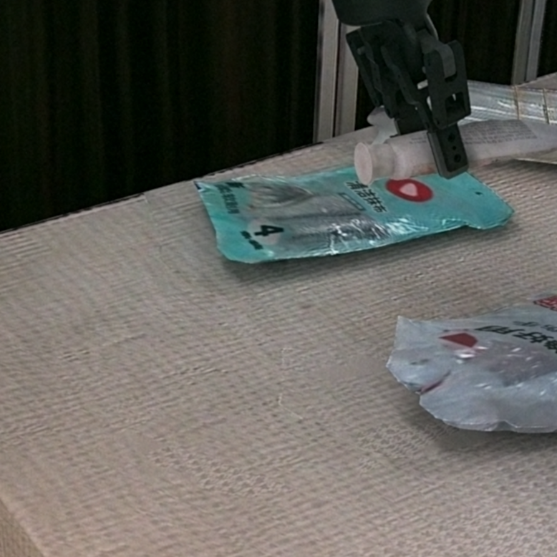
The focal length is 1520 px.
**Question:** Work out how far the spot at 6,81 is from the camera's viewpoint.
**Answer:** 134.5 cm.

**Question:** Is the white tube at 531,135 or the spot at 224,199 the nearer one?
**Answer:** The white tube at 531,135.

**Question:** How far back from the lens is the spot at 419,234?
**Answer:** 127.6 cm.

